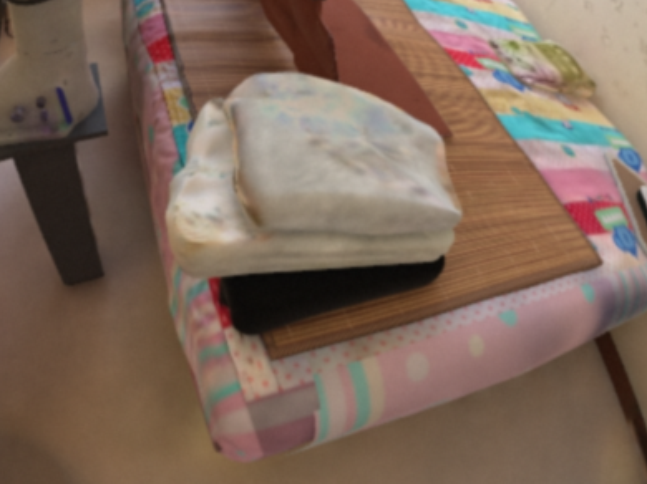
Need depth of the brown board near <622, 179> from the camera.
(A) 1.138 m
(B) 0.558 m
(A) 1.138 m
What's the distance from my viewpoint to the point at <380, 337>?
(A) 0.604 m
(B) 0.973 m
(A) 0.604 m
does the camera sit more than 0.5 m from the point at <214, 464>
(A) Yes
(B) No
(A) Yes
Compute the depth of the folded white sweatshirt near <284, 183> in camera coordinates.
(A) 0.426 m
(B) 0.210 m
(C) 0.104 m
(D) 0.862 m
(A) 0.426 m
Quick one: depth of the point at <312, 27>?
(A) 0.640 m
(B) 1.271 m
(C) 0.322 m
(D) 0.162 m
(A) 0.640 m
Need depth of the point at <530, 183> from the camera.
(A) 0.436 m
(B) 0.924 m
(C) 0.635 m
(B) 0.924 m
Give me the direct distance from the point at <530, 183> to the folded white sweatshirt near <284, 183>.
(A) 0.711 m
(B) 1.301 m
(A) 0.711 m
